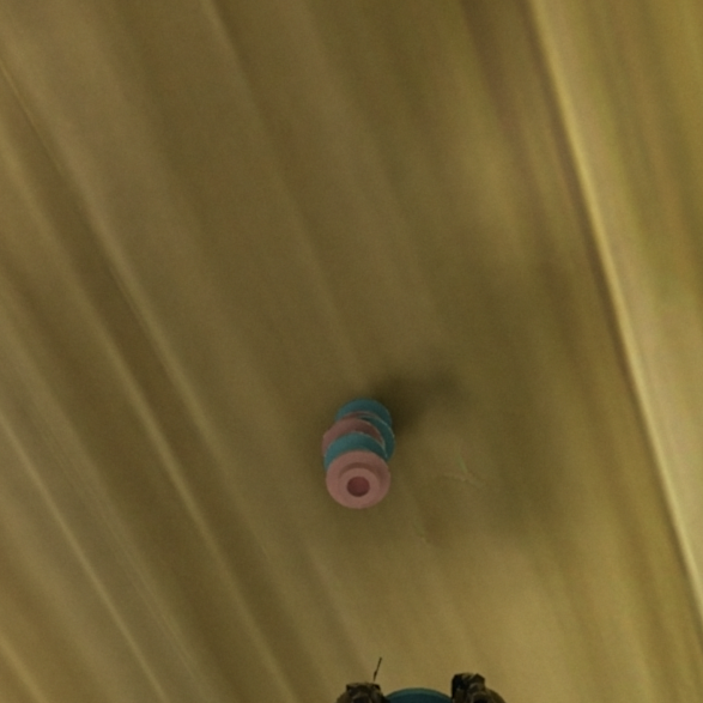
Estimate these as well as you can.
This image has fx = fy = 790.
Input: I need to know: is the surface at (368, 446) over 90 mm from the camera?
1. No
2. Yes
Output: 2.
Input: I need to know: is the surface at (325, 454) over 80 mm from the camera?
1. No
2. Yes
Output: 2.
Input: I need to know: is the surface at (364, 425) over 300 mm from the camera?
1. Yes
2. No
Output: 2.
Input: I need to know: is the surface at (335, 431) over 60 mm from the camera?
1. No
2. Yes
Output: 2.
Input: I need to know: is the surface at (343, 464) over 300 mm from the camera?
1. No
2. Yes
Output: 1.
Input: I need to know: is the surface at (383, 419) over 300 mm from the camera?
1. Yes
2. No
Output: 2.
